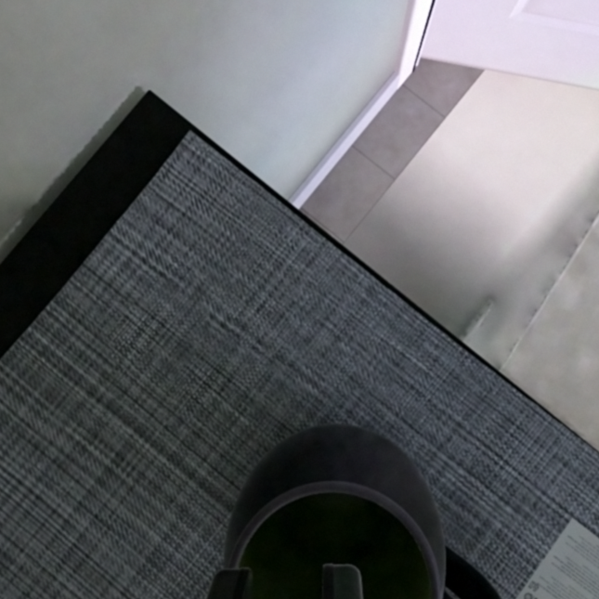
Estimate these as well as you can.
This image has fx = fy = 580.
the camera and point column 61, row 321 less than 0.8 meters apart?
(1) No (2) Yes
2
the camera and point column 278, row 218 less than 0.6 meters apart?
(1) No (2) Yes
2
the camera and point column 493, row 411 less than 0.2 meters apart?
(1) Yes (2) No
2
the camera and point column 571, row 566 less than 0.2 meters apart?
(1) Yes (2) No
2
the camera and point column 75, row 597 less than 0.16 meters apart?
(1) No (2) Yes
1
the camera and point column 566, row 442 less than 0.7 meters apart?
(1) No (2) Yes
2
